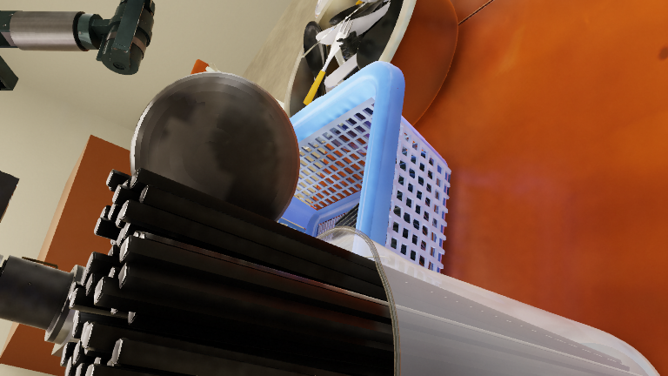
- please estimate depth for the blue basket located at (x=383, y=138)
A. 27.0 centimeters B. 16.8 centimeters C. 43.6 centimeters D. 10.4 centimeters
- C
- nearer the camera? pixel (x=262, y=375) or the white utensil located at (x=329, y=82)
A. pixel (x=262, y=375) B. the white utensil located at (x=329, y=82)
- A
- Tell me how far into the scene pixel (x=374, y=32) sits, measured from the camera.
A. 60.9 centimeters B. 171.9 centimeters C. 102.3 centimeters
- A
